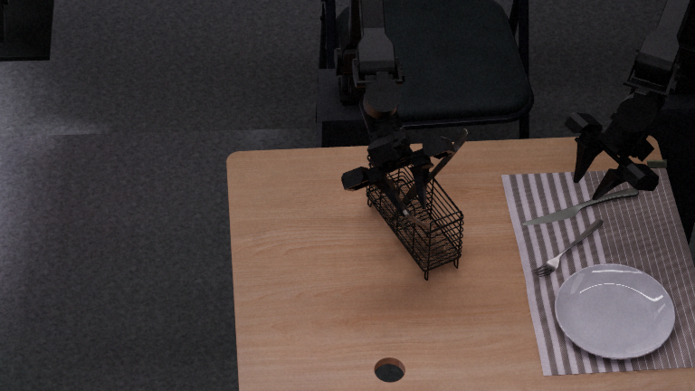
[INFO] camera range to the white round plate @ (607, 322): 306 cm
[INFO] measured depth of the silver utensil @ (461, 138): 307 cm
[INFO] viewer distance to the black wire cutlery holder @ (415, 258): 311 cm
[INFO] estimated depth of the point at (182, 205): 405 cm
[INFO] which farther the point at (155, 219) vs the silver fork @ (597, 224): the point at (155, 219)
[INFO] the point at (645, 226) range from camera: 322 cm
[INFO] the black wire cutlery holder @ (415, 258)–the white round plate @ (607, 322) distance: 34 cm
